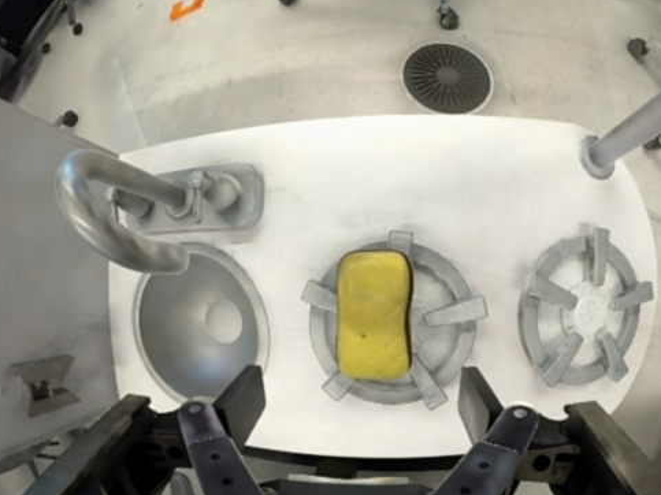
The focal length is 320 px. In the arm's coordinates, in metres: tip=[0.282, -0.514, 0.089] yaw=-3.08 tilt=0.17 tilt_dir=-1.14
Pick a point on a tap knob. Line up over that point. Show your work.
Tap knob: pixel (212, 193)
Where the gripper would land: (371, 352)
Offset right in the picture: about -0.122 m
Offset up in the picture: about 0.106 m
Picture right, in the arm's axes = (cos(yaw), sin(yaw)) = (cos(-3.08), sin(-3.08)) = (-0.998, -0.062)
Picture up, in the arm's axes = (-sin(yaw), cos(yaw)) = (0.062, -0.998)
Move = offset right * picture right + offset up * picture up = -0.122 * (-0.998, -0.062) + 0.106 * (0.062, -0.998) = (0.128, -0.098) m
Goal = tip + move = (0.282, -0.514) + (0.128, -0.098) = (0.410, -0.612) m
Length of the move = sqrt(0.128^2 + (-0.098)^2) = 0.161 m
Lined up already (within 0.02 m)? 0.161 >= 0.02, so no
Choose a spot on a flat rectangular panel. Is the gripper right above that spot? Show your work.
Flat rectangular panel: pixel (92, 419)
Where the gripper would land: (371, 352)
Offset right in the picture: about -0.297 m
Offset up in the picture: about -0.117 m
Picture right, in the arm's axes = (cos(yaw), sin(yaw)) = (cos(-3.08), sin(-3.08)) = (-0.998, -0.062)
Picture up, in the arm's axes = (-sin(yaw), cos(yaw)) = (0.062, -0.998)
Move = offset right * picture right + offset up * picture up = -0.297 * (-0.998, -0.062) + (-0.117) * (0.062, -0.998) = (0.289, 0.135) m
Goal = tip + move = (0.282, -0.514) + (0.289, 0.135) = (0.571, -0.379) m
Length of the move = sqrt(0.289^2 + 0.135^2) = 0.319 m
Lined up (within 0.02 m)? 0.319 >= 0.02, so no
